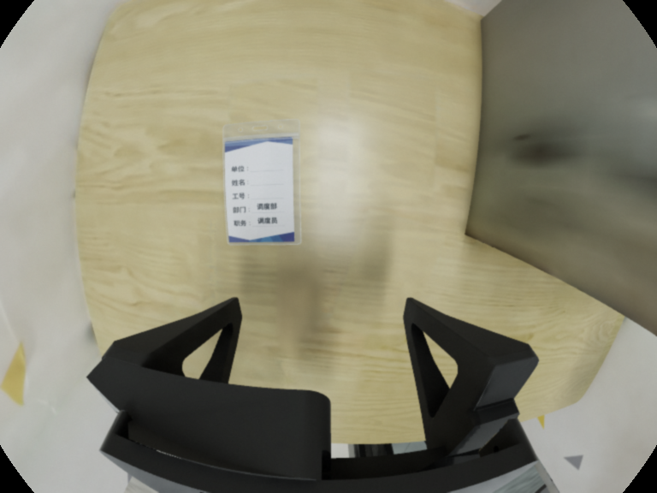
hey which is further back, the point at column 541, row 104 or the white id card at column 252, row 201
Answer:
The white id card at column 252, row 201 is the farther one.
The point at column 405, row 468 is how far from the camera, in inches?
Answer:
Estimated at 2.7 in.
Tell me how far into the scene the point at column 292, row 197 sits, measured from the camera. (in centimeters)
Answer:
That's 24.1 cm.
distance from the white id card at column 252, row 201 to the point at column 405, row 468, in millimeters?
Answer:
It comes to 233 mm.
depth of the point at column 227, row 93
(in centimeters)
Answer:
I'd estimate 21.6 cm.
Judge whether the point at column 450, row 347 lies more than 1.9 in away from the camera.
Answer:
Yes.
